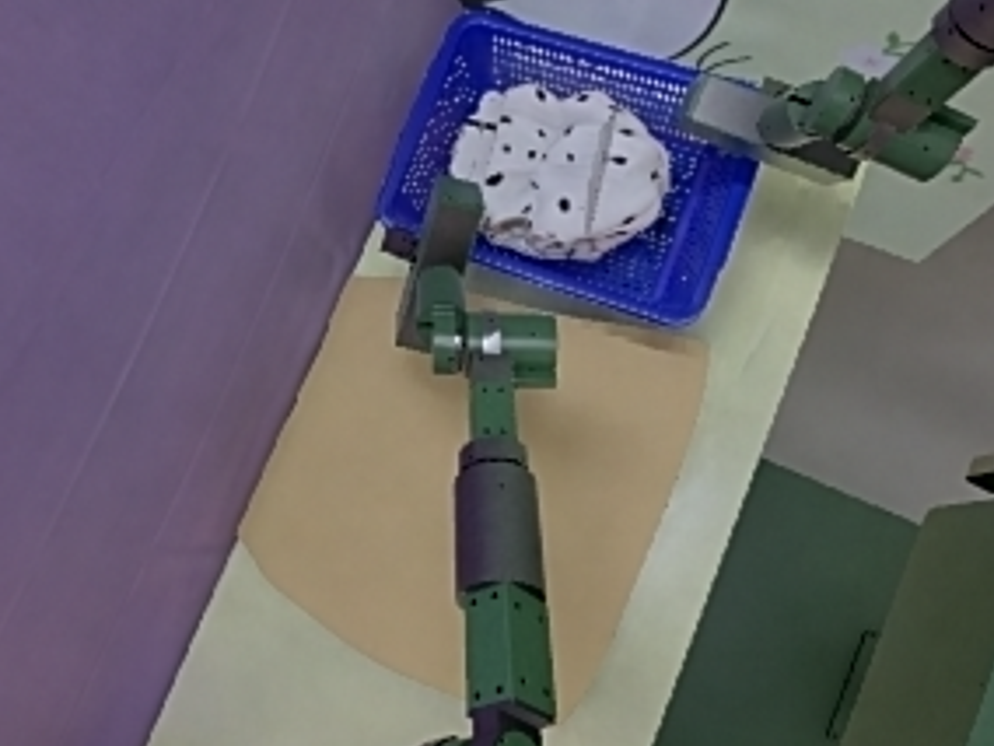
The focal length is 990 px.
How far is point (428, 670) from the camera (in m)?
1.040
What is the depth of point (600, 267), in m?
1.092
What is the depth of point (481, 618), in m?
0.624
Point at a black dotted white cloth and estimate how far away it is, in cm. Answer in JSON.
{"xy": [530, 166], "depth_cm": 101.7}
